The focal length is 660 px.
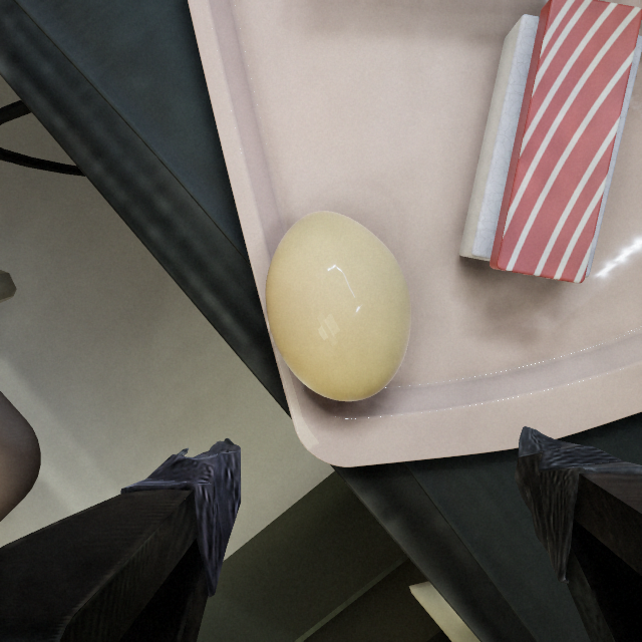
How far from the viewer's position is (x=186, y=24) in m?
0.216

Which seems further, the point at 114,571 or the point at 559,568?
the point at 559,568

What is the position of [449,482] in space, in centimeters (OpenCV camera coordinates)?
(4.5, 5.6, 23.0)

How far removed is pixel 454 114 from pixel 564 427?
108 millimetres

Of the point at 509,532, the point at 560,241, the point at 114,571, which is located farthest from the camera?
the point at 509,532

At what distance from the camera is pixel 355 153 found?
0.217 meters

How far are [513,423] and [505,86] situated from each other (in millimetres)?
105

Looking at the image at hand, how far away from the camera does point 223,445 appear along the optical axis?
140mm

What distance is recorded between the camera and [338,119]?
21.6cm

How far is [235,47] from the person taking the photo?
0.693 ft

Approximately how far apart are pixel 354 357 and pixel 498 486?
0.085 m

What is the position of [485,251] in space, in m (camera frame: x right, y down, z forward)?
(0.049, -0.021, 0.197)

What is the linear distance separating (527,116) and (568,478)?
0.108m

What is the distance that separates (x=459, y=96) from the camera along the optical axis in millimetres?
214

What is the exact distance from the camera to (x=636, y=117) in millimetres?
213

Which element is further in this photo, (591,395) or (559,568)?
(591,395)

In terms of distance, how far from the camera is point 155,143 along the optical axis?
8.67 inches
